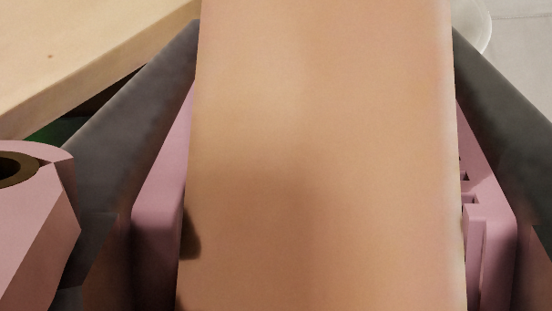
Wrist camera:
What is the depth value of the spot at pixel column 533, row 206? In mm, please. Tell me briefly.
About 56 millimetres from the camera.
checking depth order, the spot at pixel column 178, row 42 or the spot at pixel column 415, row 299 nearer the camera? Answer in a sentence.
The spot at pixel column 415, row 299 is closest.
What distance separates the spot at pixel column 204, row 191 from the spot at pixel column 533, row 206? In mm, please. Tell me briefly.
About 22 millimetres apart.
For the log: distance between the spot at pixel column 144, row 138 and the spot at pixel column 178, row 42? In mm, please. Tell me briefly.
Straight line: 32 millimetres.
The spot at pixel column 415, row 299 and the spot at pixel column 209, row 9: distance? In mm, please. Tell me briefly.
26 millimetres or so.
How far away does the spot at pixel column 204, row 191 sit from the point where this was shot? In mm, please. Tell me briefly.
Somewhere near 60 millimetres.
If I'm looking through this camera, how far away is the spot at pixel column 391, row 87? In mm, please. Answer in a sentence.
It's 63 millimetres away.
